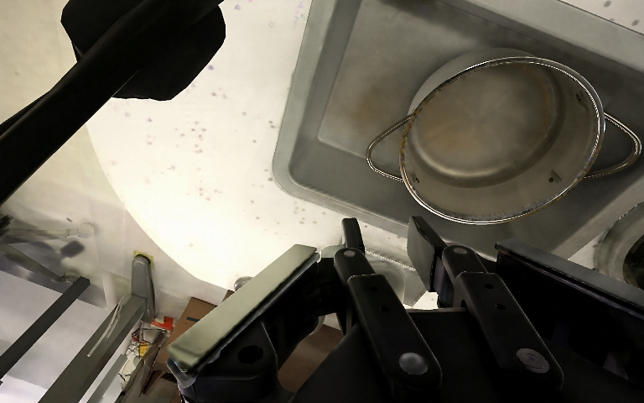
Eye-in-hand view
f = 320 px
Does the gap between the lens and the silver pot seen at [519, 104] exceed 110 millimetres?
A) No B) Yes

B) Yes

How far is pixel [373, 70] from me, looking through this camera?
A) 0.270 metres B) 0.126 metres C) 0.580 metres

A) 0.270 metres

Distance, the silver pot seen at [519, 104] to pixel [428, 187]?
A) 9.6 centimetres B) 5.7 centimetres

A) 9.6 centimetres

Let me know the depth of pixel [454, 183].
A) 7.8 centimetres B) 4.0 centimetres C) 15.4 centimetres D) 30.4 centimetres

D) 30.4 centimetres

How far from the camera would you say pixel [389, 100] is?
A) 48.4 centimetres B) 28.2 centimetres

B) 28.2 centimetres

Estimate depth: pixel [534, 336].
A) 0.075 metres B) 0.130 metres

A) 0.075 metres

